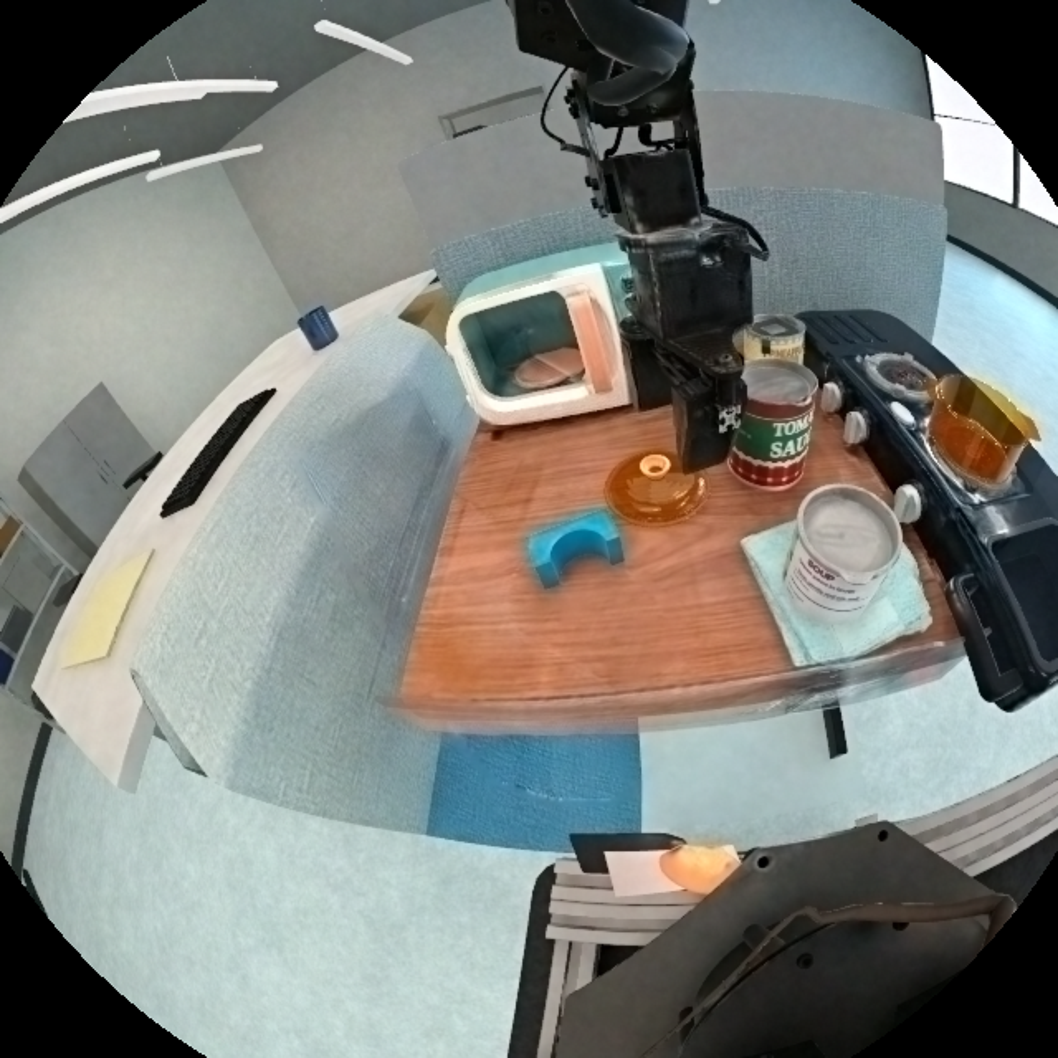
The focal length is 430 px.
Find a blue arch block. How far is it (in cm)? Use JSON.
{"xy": [582, 529], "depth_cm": 29.3}
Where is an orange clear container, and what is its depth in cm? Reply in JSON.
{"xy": [966, 440], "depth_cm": 17.6}
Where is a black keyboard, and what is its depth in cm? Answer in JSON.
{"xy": [182, 491], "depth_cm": 58.9}
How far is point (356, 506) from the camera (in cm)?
39.9
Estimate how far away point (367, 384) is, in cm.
48.2
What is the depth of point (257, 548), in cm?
31.2
